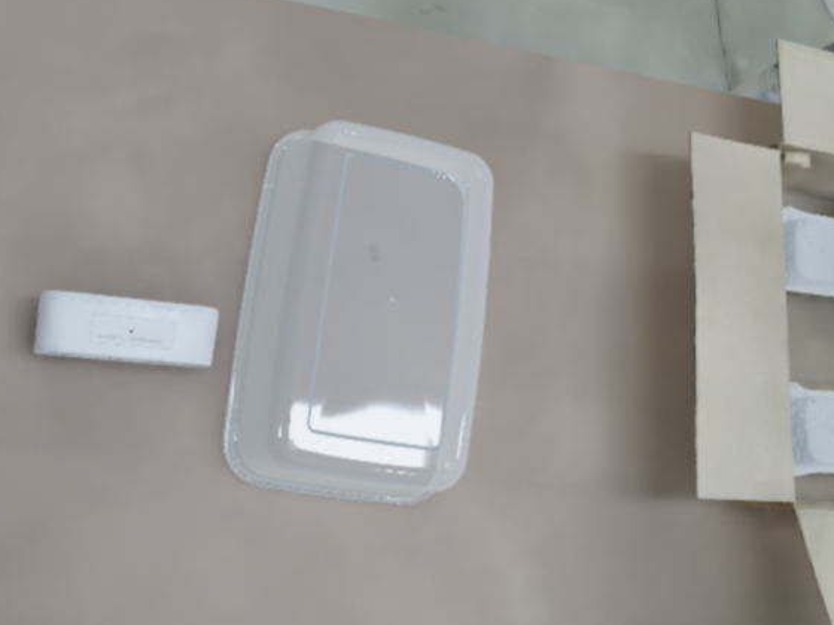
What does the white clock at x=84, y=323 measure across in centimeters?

About 4.9 centimeters.

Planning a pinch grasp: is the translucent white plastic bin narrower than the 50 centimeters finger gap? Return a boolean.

True

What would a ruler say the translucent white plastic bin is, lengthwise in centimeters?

About 31.4 centimeters.

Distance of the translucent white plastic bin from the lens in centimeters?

About 85.3 centimeters.

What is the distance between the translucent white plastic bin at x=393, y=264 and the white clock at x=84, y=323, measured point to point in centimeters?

About 25.1 centimeters.

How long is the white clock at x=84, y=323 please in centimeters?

About 13.6 centimeters.

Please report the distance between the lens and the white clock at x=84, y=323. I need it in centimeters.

About 78.1 centimeters.

